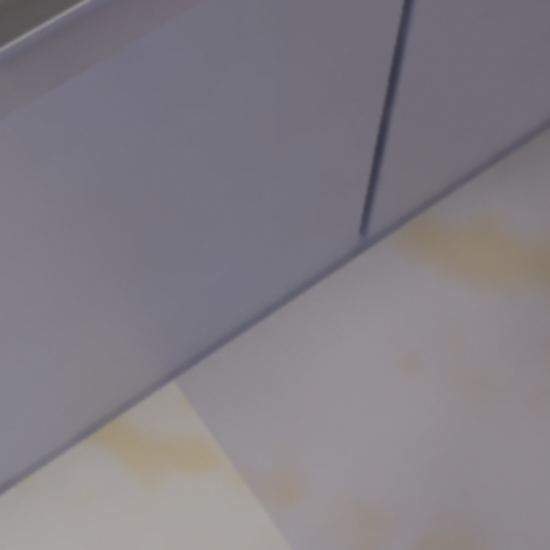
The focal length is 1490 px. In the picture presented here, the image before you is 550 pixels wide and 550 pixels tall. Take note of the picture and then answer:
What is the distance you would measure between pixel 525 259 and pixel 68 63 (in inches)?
31.88

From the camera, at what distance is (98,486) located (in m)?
1.133

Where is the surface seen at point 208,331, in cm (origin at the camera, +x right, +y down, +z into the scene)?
(-4.6, 3.9, 104.5)

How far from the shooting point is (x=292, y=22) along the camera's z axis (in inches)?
27.66

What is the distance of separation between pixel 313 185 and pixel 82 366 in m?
0.183

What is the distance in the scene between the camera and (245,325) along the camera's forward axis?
45.78 inches

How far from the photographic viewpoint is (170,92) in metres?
0.684

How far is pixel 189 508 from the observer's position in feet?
3.702

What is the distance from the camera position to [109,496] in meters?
1.130

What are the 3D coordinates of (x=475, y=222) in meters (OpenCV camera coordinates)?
(0.164, -0.043, 1.212)

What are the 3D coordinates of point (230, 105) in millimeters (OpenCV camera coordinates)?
(-22, -85, 740)

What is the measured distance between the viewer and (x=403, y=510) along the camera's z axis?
1131 mm

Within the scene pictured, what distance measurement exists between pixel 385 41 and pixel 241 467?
44.5 cm

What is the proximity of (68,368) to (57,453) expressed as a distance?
0.739ft

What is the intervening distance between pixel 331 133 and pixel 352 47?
3.80 inches

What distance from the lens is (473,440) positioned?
3.773ft

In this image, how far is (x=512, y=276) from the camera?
47.09 inches
